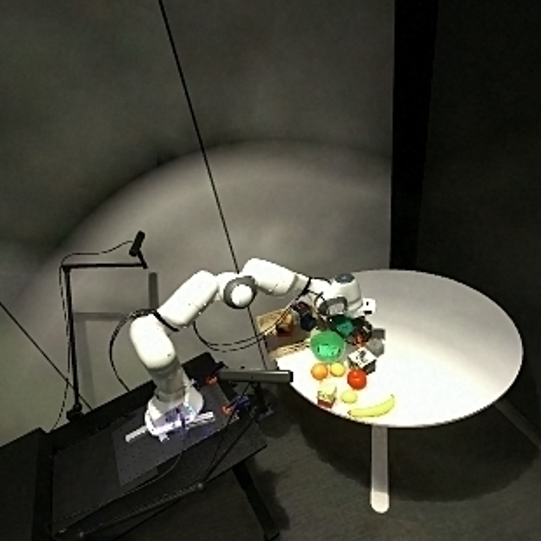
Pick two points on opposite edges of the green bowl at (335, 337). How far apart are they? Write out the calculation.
True size ≈ 15.2 cm
Edges: (309, 347), (345, 347)
Apparent size = 345 - 309 = 36 px
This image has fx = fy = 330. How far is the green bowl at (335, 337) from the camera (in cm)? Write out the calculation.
Depth = focal length × true size / apparent size = 330 × 15.2 / 36 = 139.3 cm
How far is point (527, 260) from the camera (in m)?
1.36
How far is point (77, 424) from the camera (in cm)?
139.1
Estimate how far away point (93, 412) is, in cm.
142.6
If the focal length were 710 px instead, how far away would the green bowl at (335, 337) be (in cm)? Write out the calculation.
Depth = focal length × true size / apparent size = 710 × 15.2 / 36 = 299.8 cm
